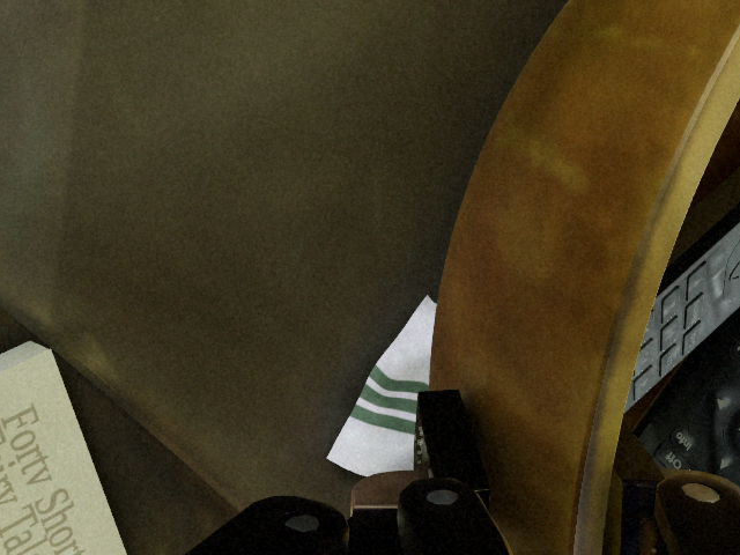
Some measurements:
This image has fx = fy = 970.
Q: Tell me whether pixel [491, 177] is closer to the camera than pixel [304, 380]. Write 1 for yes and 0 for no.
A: 1
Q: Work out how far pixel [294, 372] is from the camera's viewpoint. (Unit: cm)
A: 51.6 cm
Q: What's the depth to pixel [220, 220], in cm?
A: 47.6 cm
